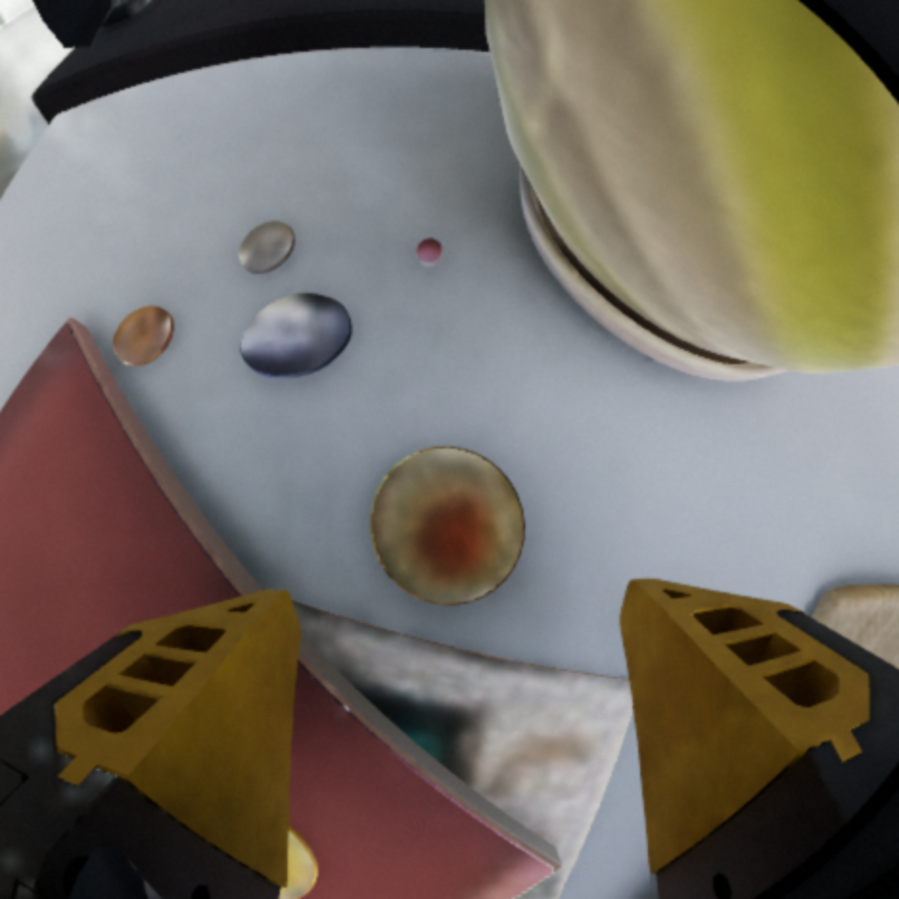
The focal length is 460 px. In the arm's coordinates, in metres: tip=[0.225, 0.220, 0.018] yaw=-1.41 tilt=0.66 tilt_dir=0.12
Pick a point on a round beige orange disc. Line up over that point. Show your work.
Round beige orange disc: at (426, 518)
Spot straight below the gripper: (456, 586)
Gap right in the image: about -0.008 m
Gap up in the image: about 0.021 m
Image right, in the arm's axes = (cos(yaw), sin(yaw)) = (cos(-1.41), sin(-1.41)) = (0.160, -0.987)
Image up, in the arm's axes = (-sin(yaw), cos(yaw)) = (0.987, 0.160)
Move = gap right * image right + gap up * image up = -0.008 * (0.160, -0.987) + 0.021 * (0.987, 0.160) = (0.019, 0.011) m
Goal = tip + move = (0.225, 0.220) + (0.019, 0.011) = (0.244, 0.231) m
Length of the move = sqrt(0.019^2 + 0.011^2) = 0.022 m
Already lined up (within 0.02 m)? 0.022 >= 0.02, so no
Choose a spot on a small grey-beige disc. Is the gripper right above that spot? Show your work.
Small grey-beige disc: at (280, 240)
Spot straight below the gripper: (456, 586)
Gap right in the image: about -0.061 m
Gap up in the image: about 0.120 m
Image right, in the arm's axes = (cos(yaw), sin(yaw)) = (cos(-1.41), sin(-1.41)) = (0.160, -0.987)
Image up, in the arm's axes = (-sin(yaw), cos(yaw)) = (0.987, 0.160)
Move = gap right * image right + gap up * image up = -0.061 * (0.160, -0.987) + 0.120 * (0.987, 0.160) = (0.109, 0.079) m
Goal = tip + move = (0.225, 0.220) + (0.109, 0.079) = (0.334, 0.299) m
Length of the move = sqrt(0.109^2 + 0.079^2) = 0.135 m
Lined up (within 0.02 m)? 0.135 >= 0.02, so no
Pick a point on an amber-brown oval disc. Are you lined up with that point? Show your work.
Amber-brown oval disc: at (138, 344)
Spot straight below the gripper: (456, 586)
Gap right in the image: about -0.116 m
Gap up in the image: about 0.084 m
Image right, in the arm's axes = (cos(yaw), sin(yaw)) = (cos(-1.41), sin(-1.41)) = (0.160, -0.987)
Image up, in the arm's axes = (-sin(yaw), cos(yaw)) = (0.987, 0.160)
Move = gap right * image right + gap up * image up = -0.116 * (0.160, -0.987) + 0.084 * (0.987, 0.160) = (0.064, 0.128) m
Goal = tip + move = (0.225, 0.220) + (0.064, 0.128) = (0.289, 0.348) m
Length of the move = sqrt(0.064^2 + 0.128^2) = 0.143 m
Lined up (within 0.02 m)? 0.143 >= 0.02, so no
